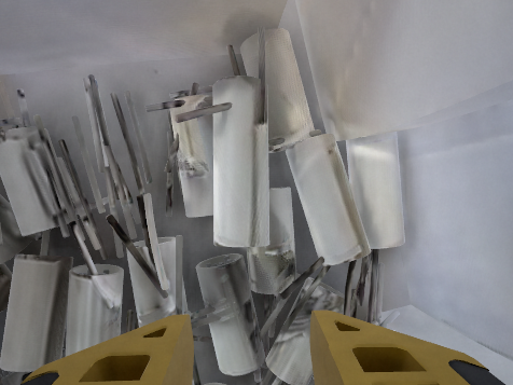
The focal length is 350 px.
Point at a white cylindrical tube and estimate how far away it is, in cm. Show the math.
Location: (245, 93)
Edges: (213, 136), (268, 136)
Apparent size = 268 − 213 = 55 px
Actual size ≈ 1.9 cm
Distance = focal length × actual size / apparent size = 350 × 1.9 / 55 = 12.1 cm
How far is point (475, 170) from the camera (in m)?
0.109
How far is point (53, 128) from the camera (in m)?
0.147
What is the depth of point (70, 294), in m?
0.135
